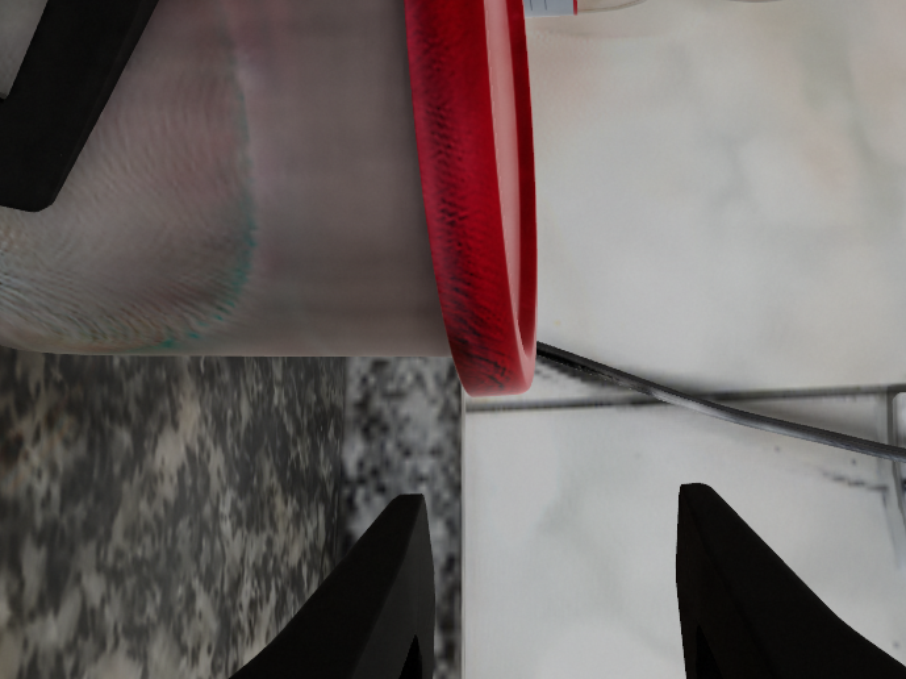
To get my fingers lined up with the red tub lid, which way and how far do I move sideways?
1.0 cm to the left
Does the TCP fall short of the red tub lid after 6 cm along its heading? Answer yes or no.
no
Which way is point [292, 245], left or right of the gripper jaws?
left
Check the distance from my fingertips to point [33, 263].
9.6 cm
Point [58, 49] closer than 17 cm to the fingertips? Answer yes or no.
yes
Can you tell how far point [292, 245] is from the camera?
15.7 cm
